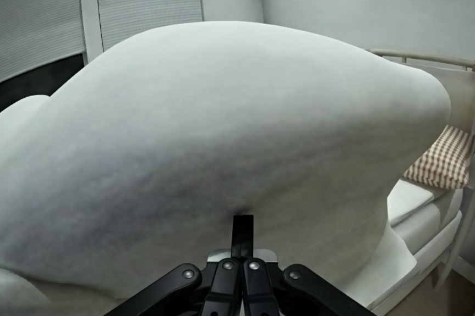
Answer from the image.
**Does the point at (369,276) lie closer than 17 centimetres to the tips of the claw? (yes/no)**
no

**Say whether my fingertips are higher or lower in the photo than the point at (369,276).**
higher

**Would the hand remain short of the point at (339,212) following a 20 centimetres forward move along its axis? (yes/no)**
no

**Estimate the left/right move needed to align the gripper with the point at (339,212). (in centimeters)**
right: 10

